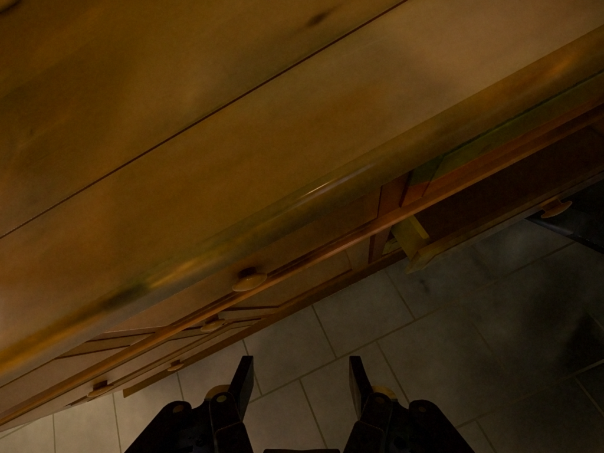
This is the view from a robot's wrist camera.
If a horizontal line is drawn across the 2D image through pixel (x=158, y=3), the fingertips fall below it.
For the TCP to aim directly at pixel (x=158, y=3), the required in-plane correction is 12.1cm left and 28.5cm up.
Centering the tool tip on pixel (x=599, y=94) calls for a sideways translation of 35.1cm right.
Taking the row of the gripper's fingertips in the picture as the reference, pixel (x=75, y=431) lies below it.
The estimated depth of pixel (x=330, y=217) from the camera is 28.6cm.
